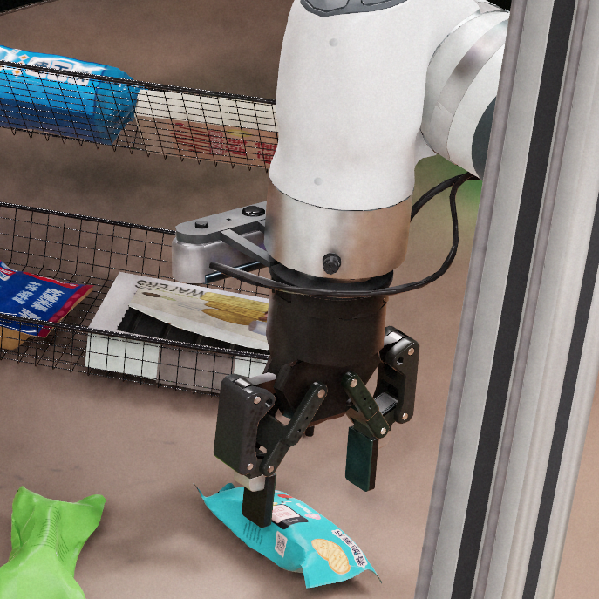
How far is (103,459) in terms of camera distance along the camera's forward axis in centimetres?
184.2

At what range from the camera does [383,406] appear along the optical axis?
1.747 m

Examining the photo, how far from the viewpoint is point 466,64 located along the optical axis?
1598mm

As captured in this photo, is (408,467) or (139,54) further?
(139,54)

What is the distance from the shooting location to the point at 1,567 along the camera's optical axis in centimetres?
166.3

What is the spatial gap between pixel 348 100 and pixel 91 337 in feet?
1.297

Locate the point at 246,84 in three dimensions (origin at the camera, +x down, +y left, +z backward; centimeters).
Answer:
(-19.6, 4.8, -246.4)

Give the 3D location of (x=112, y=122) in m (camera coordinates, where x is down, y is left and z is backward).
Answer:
(-0.128, 0.135, -1.954)

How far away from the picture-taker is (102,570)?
171.8 cm

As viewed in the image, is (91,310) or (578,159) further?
(91,310)

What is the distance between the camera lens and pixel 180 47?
2526 mm

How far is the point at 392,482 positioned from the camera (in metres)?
1.856

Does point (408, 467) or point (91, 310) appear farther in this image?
point (91, 310)

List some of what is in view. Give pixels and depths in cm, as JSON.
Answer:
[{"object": "green snack bag", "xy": [57, 595], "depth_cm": 165.6}, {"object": "turquoise chips bag", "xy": [330, 558], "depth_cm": 170.5}]

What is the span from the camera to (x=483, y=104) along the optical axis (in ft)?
5.194

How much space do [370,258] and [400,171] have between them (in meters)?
0.055

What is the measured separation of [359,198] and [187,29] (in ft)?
3.282

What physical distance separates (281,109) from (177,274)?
0.146m
